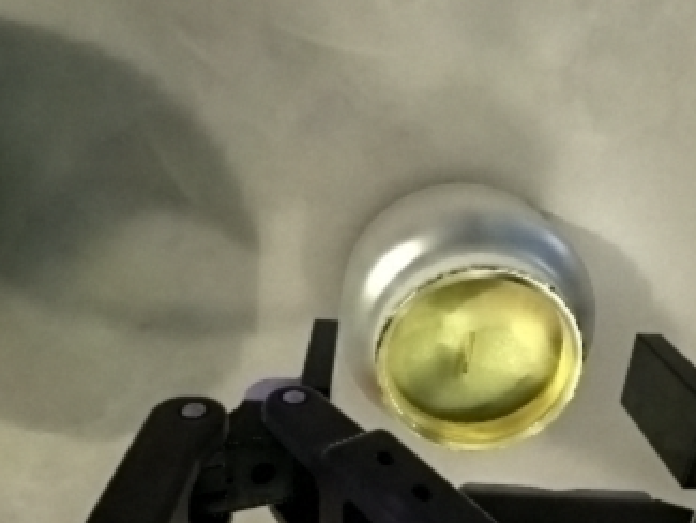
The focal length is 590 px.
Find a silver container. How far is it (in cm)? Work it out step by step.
Pixel: (472, 314)
Endpoints: (360, 239), (573, 394)
Apparent span = sqrt((573 - 360)^2 + (394 - 239)^2) = 263 px
True span: about 7.9 cm
Distance from the camera = focal length * true span / apparent span = 590 * 7.9 / 263 = 17.7 cm
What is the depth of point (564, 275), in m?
0.171
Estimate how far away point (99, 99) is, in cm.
19.8
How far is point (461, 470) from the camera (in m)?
0.252
